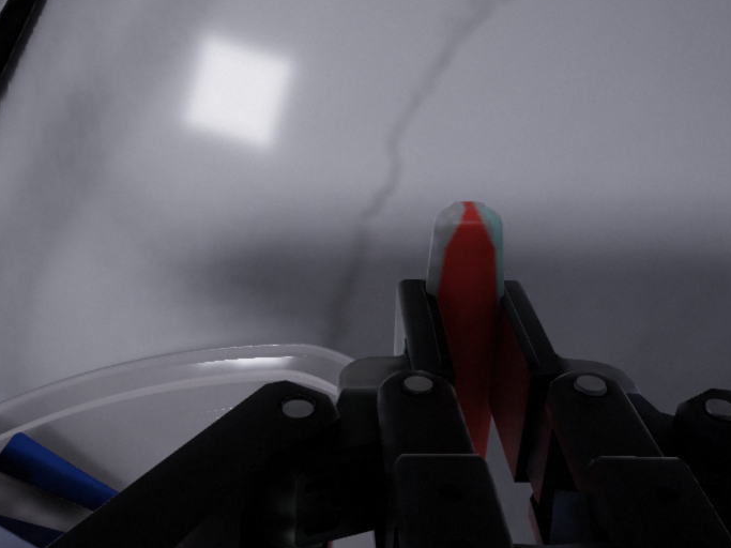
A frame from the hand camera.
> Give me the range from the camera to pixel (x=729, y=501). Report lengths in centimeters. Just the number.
13
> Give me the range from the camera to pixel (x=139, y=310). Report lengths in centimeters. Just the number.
28
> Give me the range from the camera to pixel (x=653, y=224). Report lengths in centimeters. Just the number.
29
